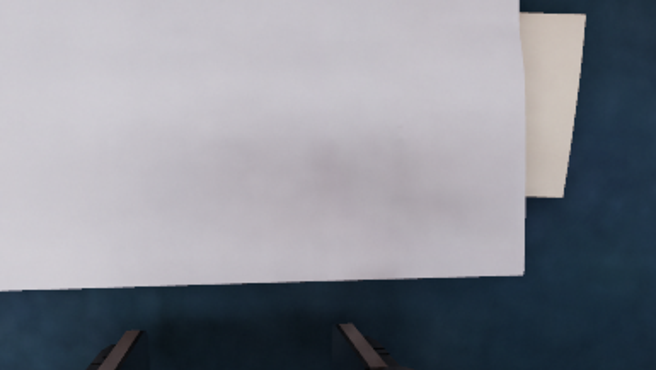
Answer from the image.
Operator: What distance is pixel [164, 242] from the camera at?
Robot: ~12.7 centimetres
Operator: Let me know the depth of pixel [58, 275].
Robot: ~11.7 centimetres
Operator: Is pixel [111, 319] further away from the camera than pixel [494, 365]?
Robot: no
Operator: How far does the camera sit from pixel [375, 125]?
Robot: ~14.9 centimetres
